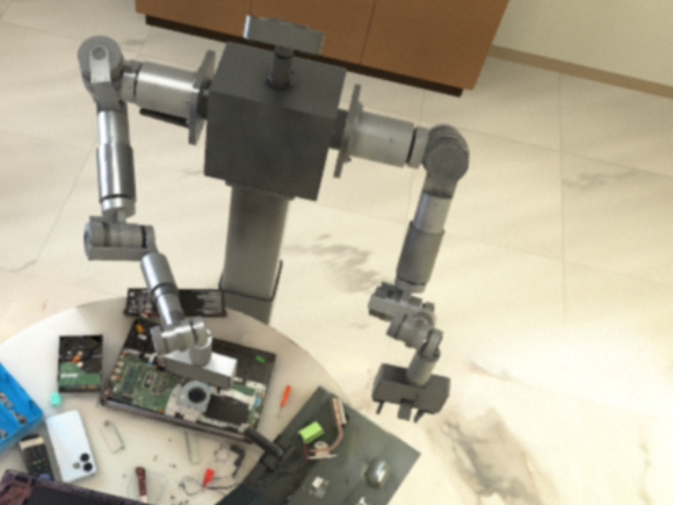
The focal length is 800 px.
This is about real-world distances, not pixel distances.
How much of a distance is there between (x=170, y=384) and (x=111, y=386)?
134 mm

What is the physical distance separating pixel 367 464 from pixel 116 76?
1.021 metres

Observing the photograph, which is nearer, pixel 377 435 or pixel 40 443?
pixel 40 443

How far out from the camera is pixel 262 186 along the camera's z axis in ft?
6.102

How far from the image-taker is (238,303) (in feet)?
7.333

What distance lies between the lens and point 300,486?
171.9cm

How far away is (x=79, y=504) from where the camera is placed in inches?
59.97

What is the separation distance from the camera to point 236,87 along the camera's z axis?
1.686m

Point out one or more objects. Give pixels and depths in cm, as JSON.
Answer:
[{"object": "white smartphone", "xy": [68, 424], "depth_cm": 175.2}, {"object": "hard drive", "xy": [78, 357], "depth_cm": 184.3}]

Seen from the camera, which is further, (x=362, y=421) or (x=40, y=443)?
(x=362, y=421)

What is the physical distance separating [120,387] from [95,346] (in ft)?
0.408

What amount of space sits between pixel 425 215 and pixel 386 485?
61.1 cm

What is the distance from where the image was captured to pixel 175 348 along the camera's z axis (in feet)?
4.994

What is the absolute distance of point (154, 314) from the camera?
1.977 m

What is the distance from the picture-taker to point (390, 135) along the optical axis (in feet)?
5.772

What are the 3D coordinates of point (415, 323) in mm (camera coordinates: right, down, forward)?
(154, 139, 1562)

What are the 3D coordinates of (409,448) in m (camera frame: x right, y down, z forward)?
(0.170, 0.458, 1.856)

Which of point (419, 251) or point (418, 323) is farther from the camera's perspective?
point (419, 251)
